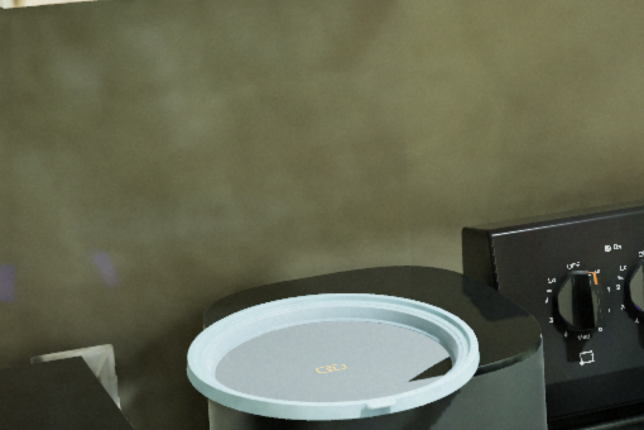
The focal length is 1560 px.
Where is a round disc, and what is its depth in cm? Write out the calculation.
Location: (251, 364)
Edges: (186, 356), (478, 356)
Span in the image = 478 − 186 = 292 px
Actual span ≈ 22.2 cm
Distance from the camera = focal length × actual span / span in the image = 1560 × 22.2 / 292 = 118.6 cm
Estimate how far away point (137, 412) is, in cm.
140.5
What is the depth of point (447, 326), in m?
1.239
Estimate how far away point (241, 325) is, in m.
1.255
